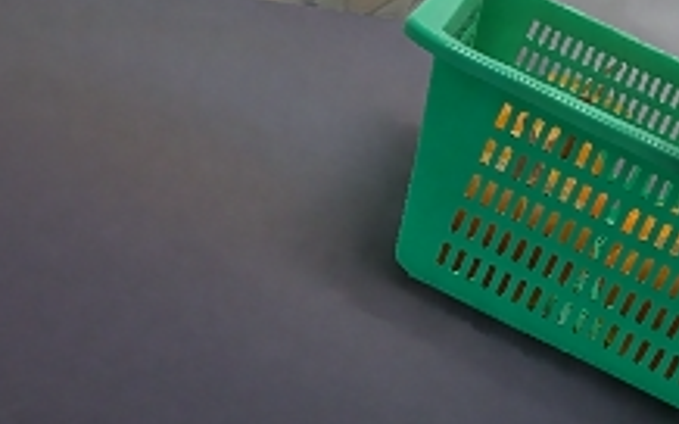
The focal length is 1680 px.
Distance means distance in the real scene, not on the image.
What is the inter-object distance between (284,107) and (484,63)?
26.9 cm

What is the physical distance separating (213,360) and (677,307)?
0.228 metres

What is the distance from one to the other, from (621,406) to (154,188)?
0.677ft

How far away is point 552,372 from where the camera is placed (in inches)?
26.83

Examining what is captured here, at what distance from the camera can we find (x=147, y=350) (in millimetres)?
524

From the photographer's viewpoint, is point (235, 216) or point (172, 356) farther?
point (235, 216)

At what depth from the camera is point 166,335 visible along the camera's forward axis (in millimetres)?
542

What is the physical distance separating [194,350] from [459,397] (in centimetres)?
11.4

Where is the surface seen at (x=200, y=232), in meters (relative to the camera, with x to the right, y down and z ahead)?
(-0.054, 0.008, 0.651)

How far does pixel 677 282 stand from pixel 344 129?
0.268 meters

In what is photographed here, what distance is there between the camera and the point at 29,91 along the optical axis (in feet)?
2.373

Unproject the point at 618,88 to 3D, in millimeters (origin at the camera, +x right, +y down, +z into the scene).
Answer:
(160, -71, 967)

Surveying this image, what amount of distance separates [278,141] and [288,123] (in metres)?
0.046

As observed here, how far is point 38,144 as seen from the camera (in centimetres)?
66.2

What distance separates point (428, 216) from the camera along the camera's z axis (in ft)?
2.284

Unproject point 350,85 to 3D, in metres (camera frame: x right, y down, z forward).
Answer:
(0.007, -0.078, 1.032)

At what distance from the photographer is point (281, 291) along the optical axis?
0.629 m

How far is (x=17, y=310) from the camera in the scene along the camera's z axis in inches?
20.02

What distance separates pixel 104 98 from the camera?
76.6cm
